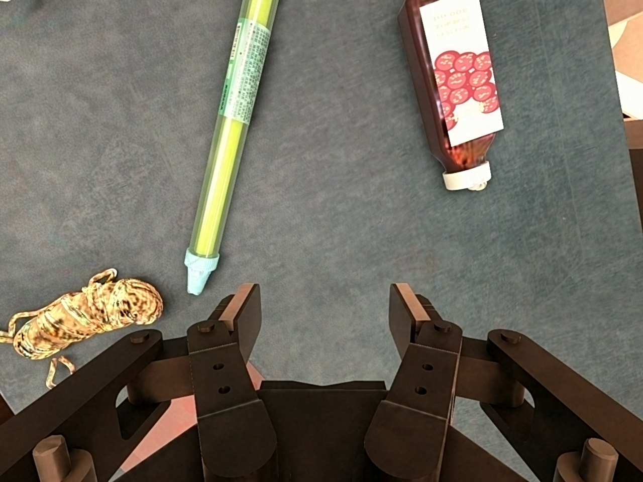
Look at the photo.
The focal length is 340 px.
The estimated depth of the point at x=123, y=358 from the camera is 9.3 centimetres.
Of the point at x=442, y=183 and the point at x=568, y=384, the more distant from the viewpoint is the point at x=442, y=183.
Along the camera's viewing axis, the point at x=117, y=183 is 34.9 centimetres out.
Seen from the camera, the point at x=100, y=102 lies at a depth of 33.0 centimetres.
